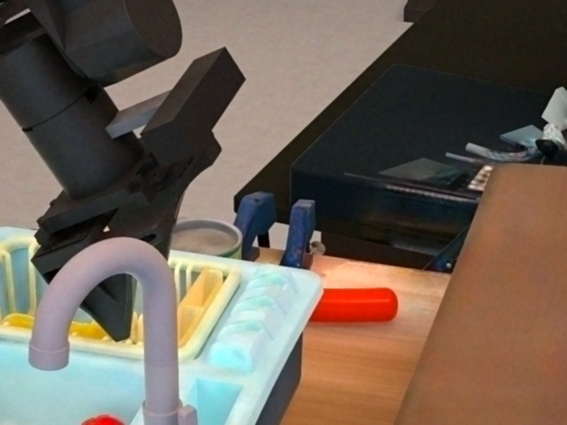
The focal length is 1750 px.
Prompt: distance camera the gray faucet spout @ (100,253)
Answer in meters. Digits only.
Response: 0.90

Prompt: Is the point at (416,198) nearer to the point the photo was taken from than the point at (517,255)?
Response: No.

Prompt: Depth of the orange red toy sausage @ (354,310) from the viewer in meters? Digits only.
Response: 1.34

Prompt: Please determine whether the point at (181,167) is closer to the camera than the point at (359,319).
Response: Yes.

